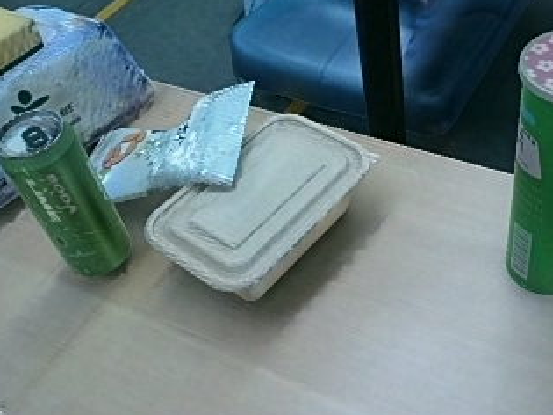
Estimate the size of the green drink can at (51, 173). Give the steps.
Actual size ≈ 15.0 cm
Opposite edges: (17, 114), (108, 272)
Size in pixels = √((108 − 17)² + (272 − 114)²) = 182 px
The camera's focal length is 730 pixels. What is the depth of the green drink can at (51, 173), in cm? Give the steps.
Distance = focal length × actual size / size in pixels = 730 × 15.0 / 182 = 60.2 cm
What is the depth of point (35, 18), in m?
0.714
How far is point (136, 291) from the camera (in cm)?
61.9
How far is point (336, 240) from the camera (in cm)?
63.4
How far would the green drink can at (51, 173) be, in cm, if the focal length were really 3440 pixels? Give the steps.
Distance = focal length × actual size / size in pixels = 3440 × 15.0 / 182 = 283.5 cm
